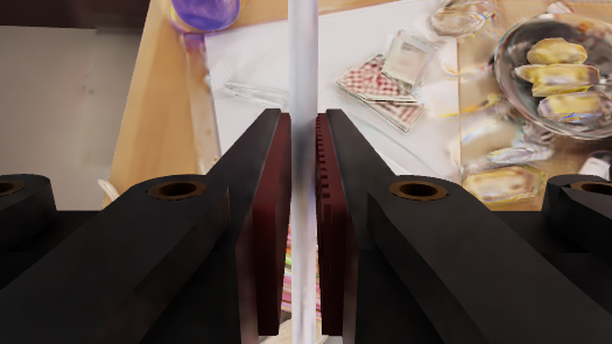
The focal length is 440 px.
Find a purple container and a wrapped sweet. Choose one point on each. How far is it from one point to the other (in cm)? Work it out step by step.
Purple container: at (194, 2), depth ≈ 43.3 cm
Wrapped sweet: at (553, 48), depth ≈ 43.6 cm
Difference across the image ≈ 35.7 cm
Depth difference = 43.6 − 43.3 = 0.3 cm
Distance = √(difference across the image² + depth difference²) = √(35.7² + 0.3²) = 35.7 cm
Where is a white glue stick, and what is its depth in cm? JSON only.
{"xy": [302, 331], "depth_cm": 13.8}
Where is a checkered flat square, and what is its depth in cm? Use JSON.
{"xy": [372, 77], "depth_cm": 43.2}
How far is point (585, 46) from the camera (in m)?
0.455
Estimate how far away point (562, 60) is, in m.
0.430
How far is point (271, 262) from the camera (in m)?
0.061
